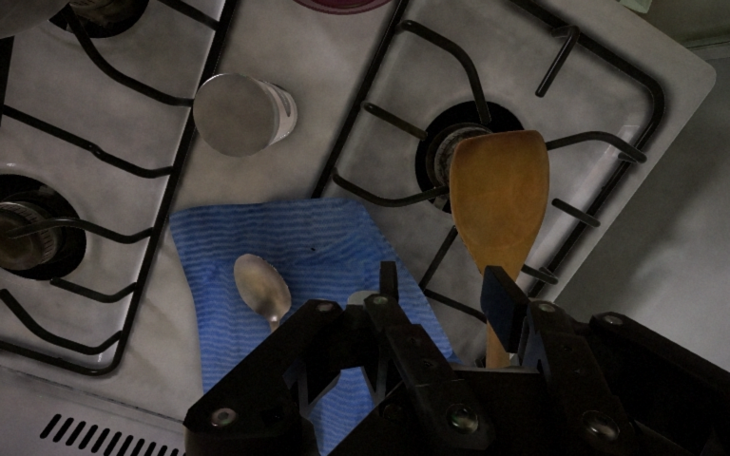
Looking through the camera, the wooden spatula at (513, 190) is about 26.1 cm away.
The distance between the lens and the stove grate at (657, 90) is 27.7 cm.
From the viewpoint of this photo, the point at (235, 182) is 28.9 cm away.
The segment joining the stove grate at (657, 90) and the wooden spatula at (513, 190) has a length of 14.4 cm.
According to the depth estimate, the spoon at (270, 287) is 28.0 cm from the camera.
